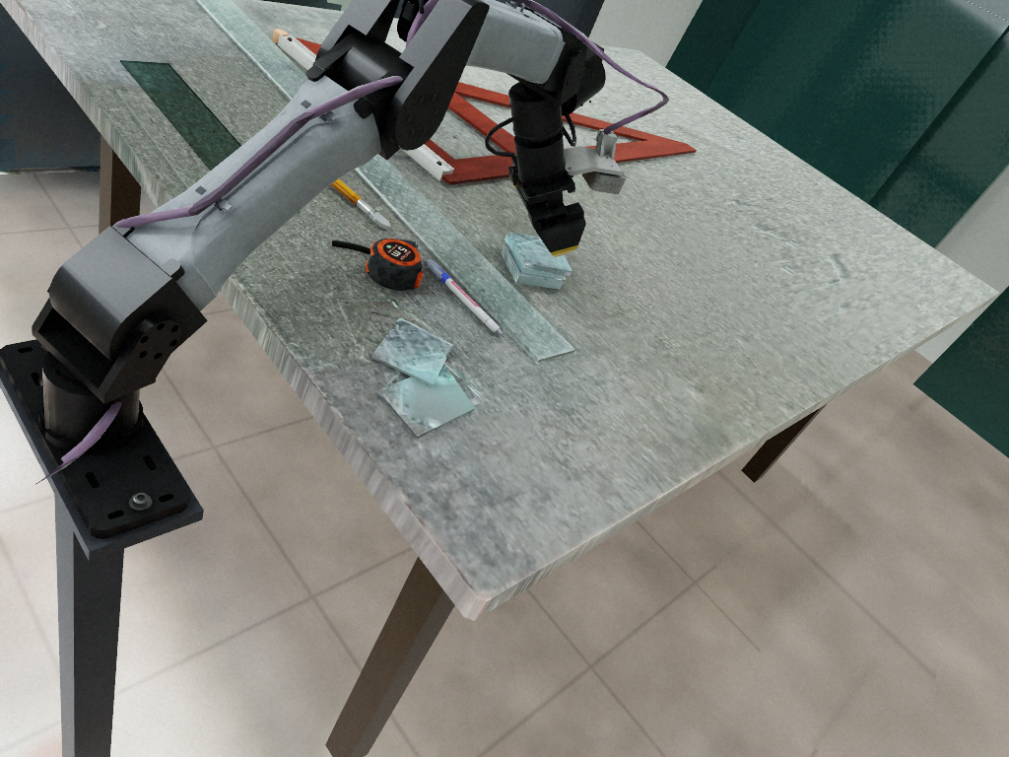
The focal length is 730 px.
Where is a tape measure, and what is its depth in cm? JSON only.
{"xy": [397, 262], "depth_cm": 83.1}
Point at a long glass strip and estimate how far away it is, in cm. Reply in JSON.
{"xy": [179, 96], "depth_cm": 99.6}
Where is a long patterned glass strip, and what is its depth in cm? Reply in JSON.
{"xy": [546, 339], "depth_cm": 88.2}
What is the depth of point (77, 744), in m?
0.86
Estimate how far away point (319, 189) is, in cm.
57.6
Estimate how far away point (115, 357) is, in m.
0.49
